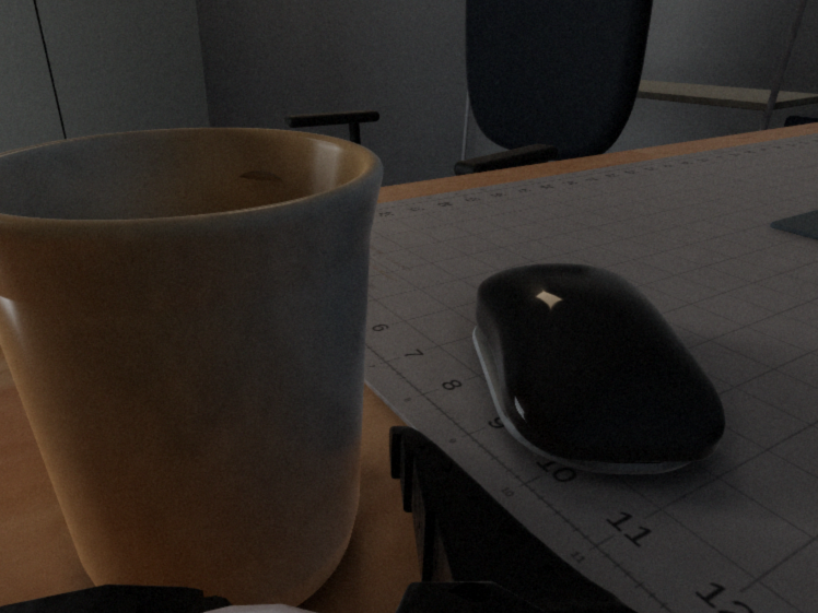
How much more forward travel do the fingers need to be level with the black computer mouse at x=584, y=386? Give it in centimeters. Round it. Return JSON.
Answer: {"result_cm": 3}
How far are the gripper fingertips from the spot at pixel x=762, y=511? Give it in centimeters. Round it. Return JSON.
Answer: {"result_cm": 12}
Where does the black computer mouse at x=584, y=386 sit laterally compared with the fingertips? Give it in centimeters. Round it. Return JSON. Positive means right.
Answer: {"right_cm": 8}
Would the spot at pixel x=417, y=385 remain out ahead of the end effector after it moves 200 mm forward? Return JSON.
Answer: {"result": false}
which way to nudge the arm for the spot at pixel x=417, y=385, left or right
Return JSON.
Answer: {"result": "right"}
